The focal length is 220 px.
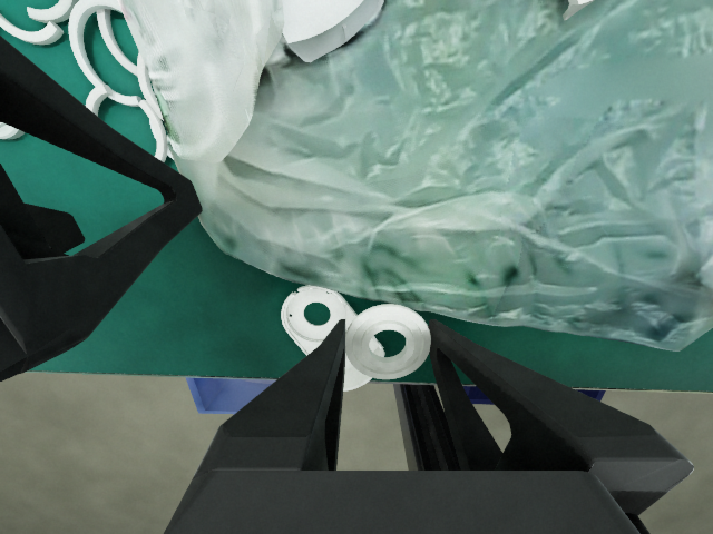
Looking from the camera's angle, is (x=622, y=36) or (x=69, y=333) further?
(x=622, y=36)

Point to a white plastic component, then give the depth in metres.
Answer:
(384,366), 0.117 metres

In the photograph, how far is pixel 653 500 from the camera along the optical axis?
45 millimetres

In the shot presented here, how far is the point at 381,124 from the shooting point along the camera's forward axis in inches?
5.37

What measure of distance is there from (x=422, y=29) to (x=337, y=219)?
11.3 cm

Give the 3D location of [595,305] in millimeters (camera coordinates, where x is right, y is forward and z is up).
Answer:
(164, 154, -26)

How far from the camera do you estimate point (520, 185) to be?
14.0 centimetres

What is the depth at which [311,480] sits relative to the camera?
3.7cm

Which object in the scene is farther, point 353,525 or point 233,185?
point 233,185

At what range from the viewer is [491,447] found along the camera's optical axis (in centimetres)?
8.3

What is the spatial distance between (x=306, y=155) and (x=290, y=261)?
0.07 m

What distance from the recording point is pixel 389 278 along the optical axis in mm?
149

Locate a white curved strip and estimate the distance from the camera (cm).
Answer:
(106, 16), 12.2 cm

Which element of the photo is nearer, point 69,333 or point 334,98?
point 69,333

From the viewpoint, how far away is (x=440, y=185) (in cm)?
14.2

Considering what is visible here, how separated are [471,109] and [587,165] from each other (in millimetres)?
82

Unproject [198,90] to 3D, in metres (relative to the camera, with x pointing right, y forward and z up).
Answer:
(-0.073, 0.104, 0.082)

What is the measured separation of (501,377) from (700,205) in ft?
0.68

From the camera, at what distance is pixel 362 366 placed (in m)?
0.12
